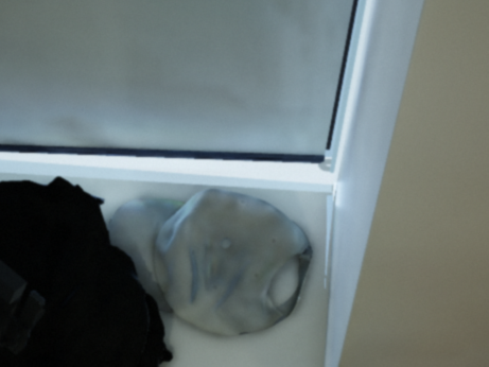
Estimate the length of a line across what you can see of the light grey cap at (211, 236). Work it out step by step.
Actual size ≈ 18.6 cm
Edges: (184, 320), (227, 191)
Apparent size = √((227 − 184)² + (320 − 191)²) = 136 px
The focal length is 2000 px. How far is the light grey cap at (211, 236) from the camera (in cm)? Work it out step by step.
Distance from the camera = focal length × actual size ÷ apparent size = 2000 × 18.6 ÷ 136 = 273.5 cm
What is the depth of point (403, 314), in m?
2.12
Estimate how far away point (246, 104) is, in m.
2.65
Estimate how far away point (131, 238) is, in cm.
277.9
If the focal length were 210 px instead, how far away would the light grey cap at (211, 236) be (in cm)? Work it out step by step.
Distance from the camera = focal length × actual size ÷ apparent size = 210 × 18.6 ÷ 136 = 28.7 cm
